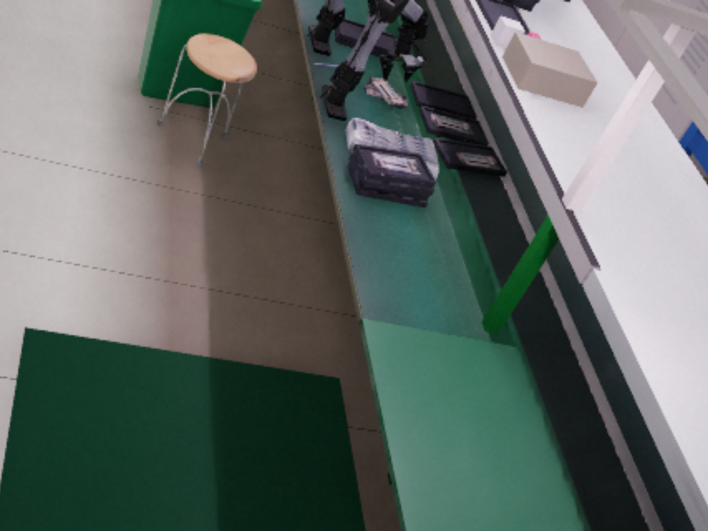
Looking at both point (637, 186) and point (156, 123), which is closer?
point (637, 186)

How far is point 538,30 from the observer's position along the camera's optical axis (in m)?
3.503

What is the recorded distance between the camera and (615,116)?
2.429 metres

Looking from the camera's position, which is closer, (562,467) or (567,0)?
(562,467)

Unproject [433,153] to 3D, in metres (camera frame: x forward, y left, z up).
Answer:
(3.388, -0.274, 0.386)

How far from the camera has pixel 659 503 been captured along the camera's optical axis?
8.366 feet

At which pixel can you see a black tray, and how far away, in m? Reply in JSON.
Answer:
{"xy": [448, 155], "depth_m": 3.528}

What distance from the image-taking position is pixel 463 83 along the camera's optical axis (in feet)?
13.345

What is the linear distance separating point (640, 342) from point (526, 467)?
0.467 meters

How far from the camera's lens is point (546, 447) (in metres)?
2.552

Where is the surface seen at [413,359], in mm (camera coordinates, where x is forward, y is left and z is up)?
(2620, -159, -250)

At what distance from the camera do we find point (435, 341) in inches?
106.82

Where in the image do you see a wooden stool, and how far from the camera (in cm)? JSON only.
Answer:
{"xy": [232, 62], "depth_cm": 409.9}

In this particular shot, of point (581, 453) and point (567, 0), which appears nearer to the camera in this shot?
point (581, 453)

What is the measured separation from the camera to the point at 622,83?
11.212 ft

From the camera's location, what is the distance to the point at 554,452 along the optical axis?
254.9 centimetres

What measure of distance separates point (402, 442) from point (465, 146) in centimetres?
154.9

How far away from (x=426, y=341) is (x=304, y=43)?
1.591m

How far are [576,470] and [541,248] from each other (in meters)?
0.589
